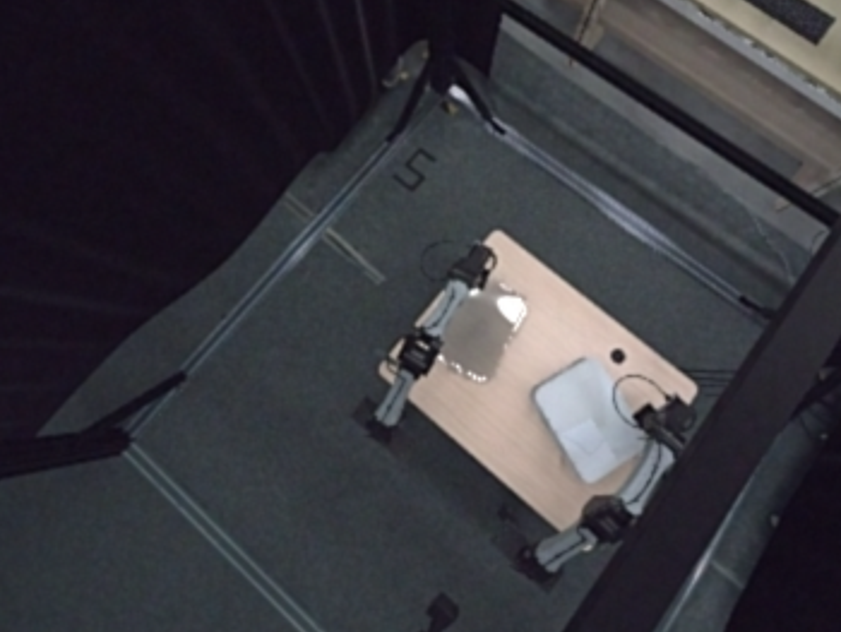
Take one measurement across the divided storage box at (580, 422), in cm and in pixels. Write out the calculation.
True size ≈ 23.8 cm
Opposite edges: (552, 441), (621, 397)
Size in pixels = √((621 - 552)² + (441 - 397)²) = 82 px
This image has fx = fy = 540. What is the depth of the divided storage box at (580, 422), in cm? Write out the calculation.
Depth = focal length × true size / size in pixels = 540 × 23.8 / 82 = 156.7 cm
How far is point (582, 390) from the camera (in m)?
1.582
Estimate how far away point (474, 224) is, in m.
2.420
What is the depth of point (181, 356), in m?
2.255
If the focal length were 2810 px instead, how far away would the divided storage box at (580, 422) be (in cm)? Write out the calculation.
Depth = focal length × true size / size in pixels = 2810 × 23.8 / 82 = 815.6 cm
